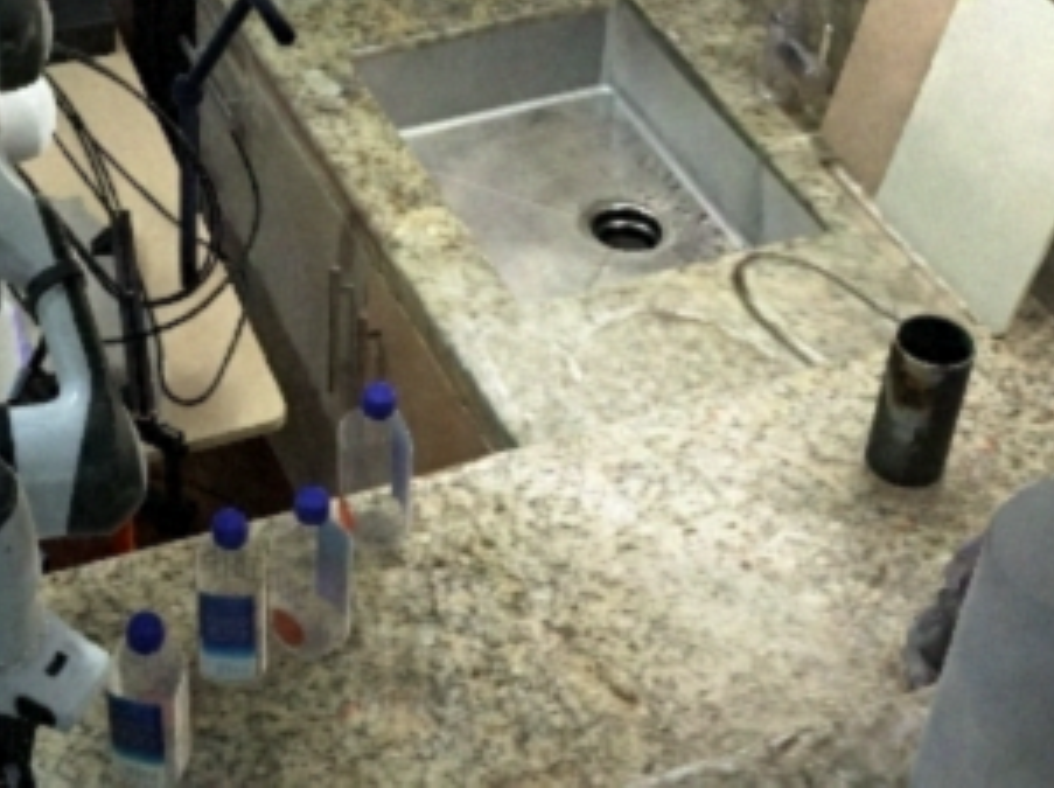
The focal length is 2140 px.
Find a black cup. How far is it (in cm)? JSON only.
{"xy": [915, 401], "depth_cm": 199.8}
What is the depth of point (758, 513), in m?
2.048
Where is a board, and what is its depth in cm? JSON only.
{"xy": [873, 110], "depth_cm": 241.3}
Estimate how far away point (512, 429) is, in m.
2.141
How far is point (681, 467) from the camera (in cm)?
209.6
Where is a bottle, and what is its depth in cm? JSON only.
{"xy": [320, 614], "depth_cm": 187.2}
